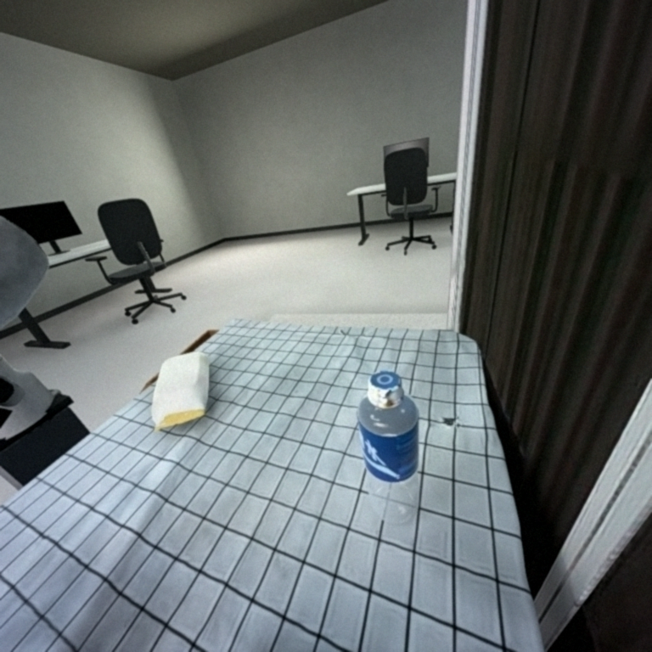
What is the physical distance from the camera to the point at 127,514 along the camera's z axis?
40.3 centimetres

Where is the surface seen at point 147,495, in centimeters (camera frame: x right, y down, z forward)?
(-27.2, 25.7, 42.4)

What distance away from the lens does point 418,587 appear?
0.285 meters

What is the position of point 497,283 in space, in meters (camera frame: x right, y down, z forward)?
(0.298, -0.073, 0.483)

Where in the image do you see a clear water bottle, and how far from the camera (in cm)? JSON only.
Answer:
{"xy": [397, 479], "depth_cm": 28.5}

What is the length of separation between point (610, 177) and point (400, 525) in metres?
0.412

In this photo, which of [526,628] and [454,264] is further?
[454,264]

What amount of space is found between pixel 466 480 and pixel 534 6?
58.9cm

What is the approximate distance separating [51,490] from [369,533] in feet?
1.711

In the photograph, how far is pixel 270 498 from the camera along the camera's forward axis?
389 millimetres

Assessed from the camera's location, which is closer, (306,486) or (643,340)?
(643,340)

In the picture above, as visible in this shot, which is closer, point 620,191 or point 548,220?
point 620,191

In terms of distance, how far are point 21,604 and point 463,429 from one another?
60.4cm

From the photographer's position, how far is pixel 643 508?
213 millimetres

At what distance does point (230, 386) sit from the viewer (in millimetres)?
625

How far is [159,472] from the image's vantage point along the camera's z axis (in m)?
0.456

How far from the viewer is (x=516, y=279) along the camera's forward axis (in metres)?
0.420

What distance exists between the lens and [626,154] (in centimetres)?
22.4
